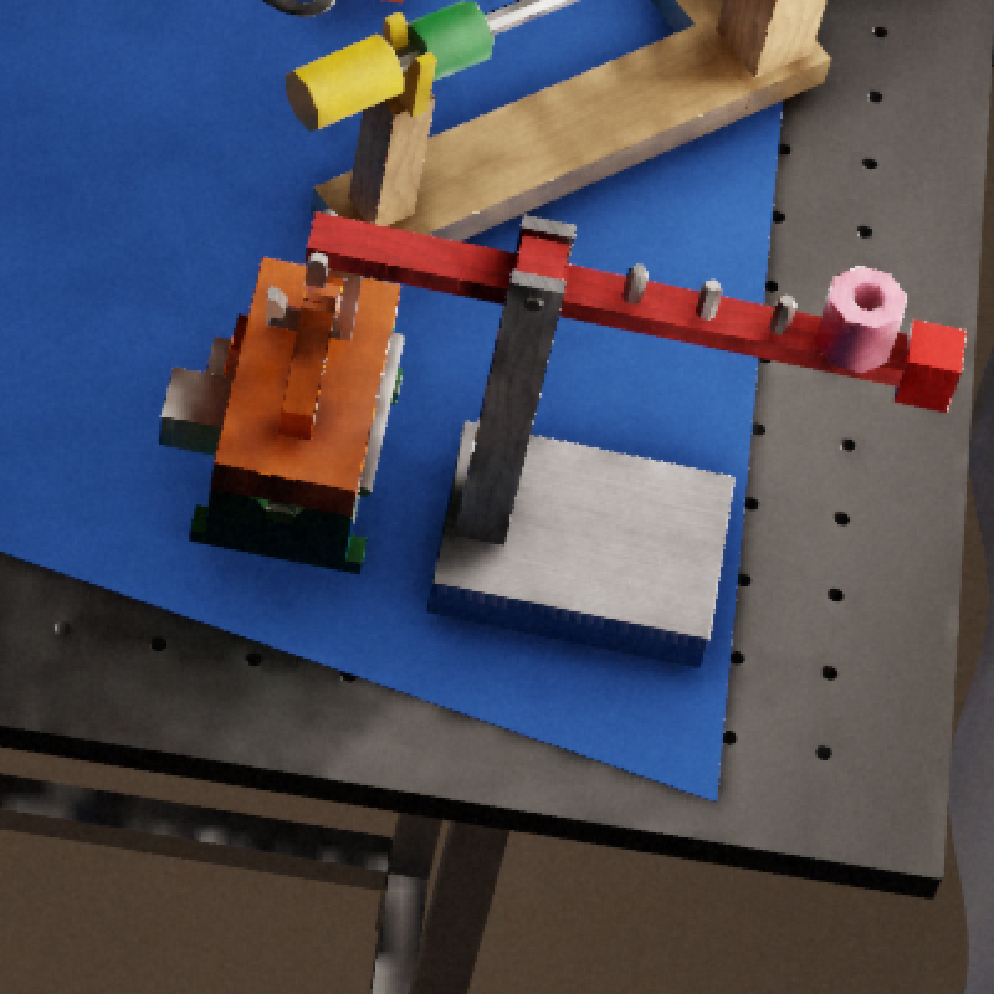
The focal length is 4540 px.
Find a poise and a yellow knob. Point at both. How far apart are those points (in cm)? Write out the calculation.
Poise: at (861, 316), depth ~ 130.8 cm
Yellow knob: at (329, 98), depth ~ 141.5 cm
Gap across the image ~ 17.2 cm
Depth gap = 141.5 - 130.8 = 10.7 cm
Distance = sqrt(gap across the image**2 + depth gap**2) = sqrt(17.2**2 + 10.7**2) = 20.3 cm
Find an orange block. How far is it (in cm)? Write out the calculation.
Position in the image: (316, 398)
Edge pixels: (169, 387), (385, 431)
Size in the image = sqrt((385 - 169)**2 + (431 - 387)**2) = 220 px
True size ~ 6.8 cm
Distance from the camera = focal length * true size / size in the image = 4540 * 6.8 / 220 = 140.3 cm
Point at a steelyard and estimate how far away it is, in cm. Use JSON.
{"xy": [545, 538], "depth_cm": 142.4}
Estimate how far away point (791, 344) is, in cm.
132.7
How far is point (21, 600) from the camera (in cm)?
141.3
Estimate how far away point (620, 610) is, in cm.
141.2
